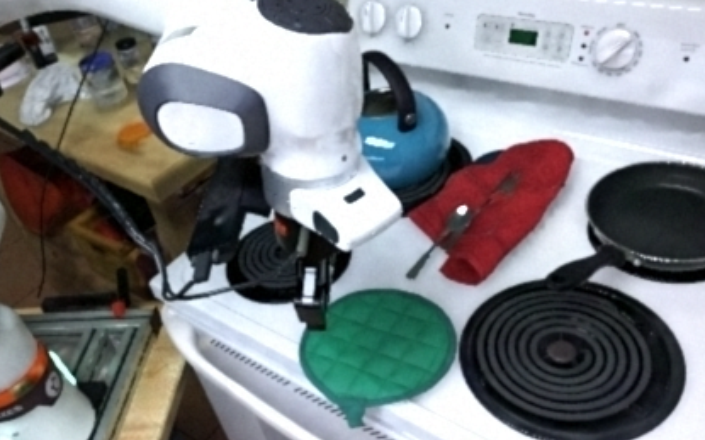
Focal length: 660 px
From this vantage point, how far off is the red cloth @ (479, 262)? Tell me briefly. Somewhere near 89.1 cm.
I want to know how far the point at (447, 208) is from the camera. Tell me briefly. Roughly 99.5 cm.
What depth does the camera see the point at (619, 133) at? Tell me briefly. The point at (619, 133) sits about 105.7 cm away.
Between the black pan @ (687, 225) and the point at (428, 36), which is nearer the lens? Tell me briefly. The black pan @ (687, 225), it seems.
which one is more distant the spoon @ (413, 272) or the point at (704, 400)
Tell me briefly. Probably the spoon @ (413, 272).
